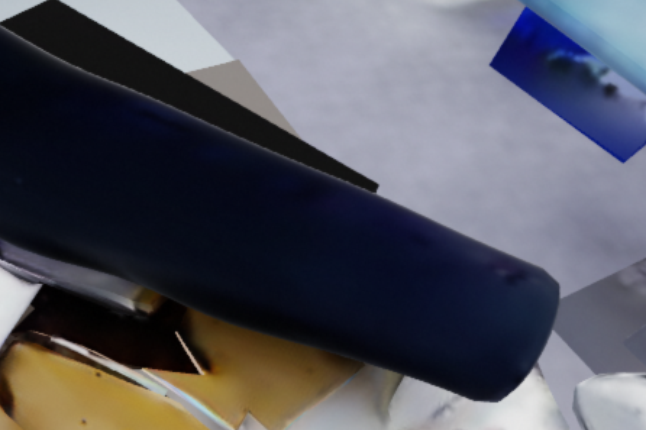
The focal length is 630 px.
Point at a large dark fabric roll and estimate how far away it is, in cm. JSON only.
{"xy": [477, 326], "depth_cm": 48.5}
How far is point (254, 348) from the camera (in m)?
0.629
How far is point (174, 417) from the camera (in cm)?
53.0
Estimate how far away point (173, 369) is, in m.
0.565
